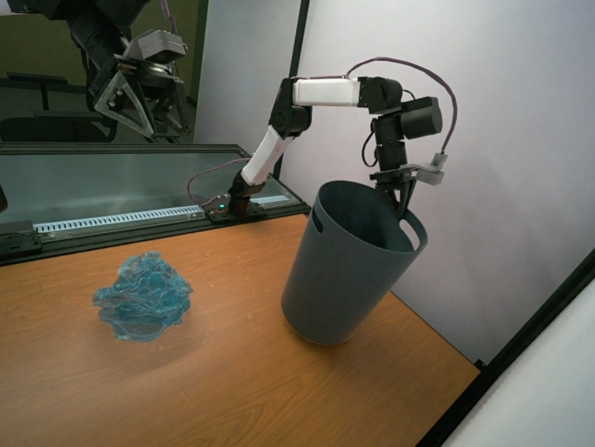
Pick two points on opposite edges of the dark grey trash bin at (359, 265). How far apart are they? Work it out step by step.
Real size ≈ 19.7 cm
Edge pixels: (304, 230), (384, 296)
Apparent size = √((384 − 304)² + (296 − 230)²) = 104 px
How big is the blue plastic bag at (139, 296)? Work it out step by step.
Real size ≈ 13.5 cm
Edge pixels: (118, 274), (168, 327)
Apparent size = √((168 − 118)² + (327 − 274)²) = 73 px
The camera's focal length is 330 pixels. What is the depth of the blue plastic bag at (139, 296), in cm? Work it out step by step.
Depth = focal length × real size / apparent size = 330 × 13.5 / 73 = 61.0 cm
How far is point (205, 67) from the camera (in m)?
1.73
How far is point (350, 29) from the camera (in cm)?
100.8
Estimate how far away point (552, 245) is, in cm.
69.8
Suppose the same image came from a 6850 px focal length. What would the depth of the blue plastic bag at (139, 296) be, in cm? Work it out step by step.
Depth = focal length × real size / apparent size = 6850 × 13.5 / 73 = 1266.8 cm
